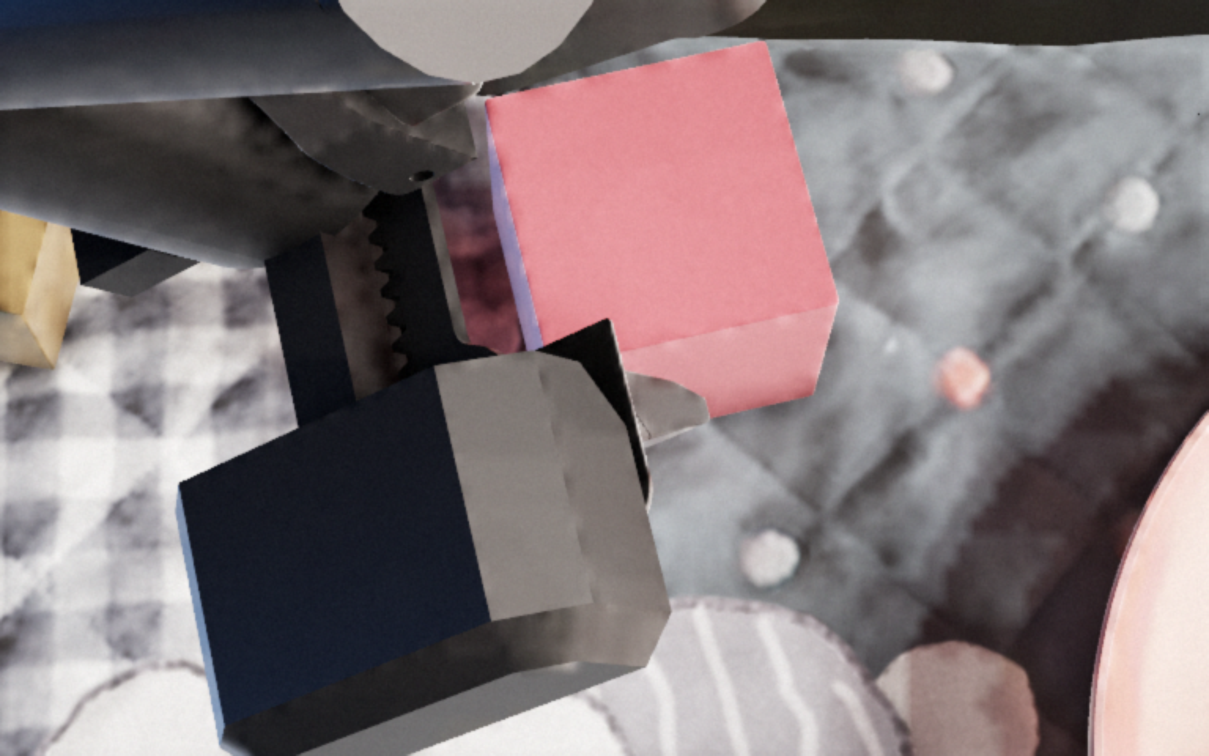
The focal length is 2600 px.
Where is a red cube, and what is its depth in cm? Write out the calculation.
Position in the image: (619, 180)
Edge pixels: (510, 278), (813, 210)
Size in the image = √((813 − 510)² + (278 − 210)²) = 311 px
Physical size ≈ 5.6 cm
Distance = focal length × physical size / size in the image = 2600 × 5.6 / 311 = 46.8 cm
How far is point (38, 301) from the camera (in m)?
0.46
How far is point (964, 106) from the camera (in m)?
0.50
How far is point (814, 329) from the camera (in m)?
0.44
